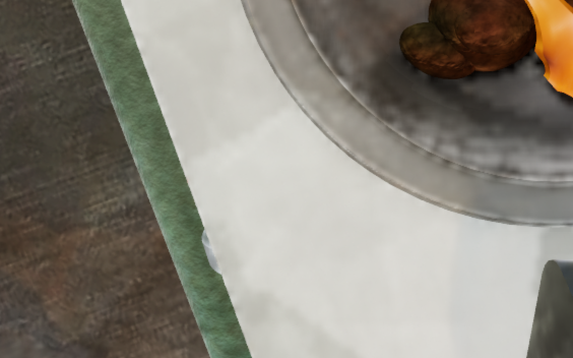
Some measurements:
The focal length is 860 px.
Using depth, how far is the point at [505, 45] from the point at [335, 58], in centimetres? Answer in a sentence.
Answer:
The distance separating the point at [505, 45] and the point at [335, 58] is roughly 5 centimetres.
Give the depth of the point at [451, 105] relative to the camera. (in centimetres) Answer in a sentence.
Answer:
Measured from the camera, the point at [451, 105] is 26 centimetres away.
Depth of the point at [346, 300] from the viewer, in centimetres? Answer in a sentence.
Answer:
Along the camera's viewing axis, the point at [346, 300] is 22 centimetres out.
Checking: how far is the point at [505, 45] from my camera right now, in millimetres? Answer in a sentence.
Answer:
The distance between the lens and the point at [505, 45] is 241 millimetres.
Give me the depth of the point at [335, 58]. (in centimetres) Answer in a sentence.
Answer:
The camera sees the point at [335, 58] at a depth of 24 centimetres.
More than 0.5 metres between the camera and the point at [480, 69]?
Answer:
no
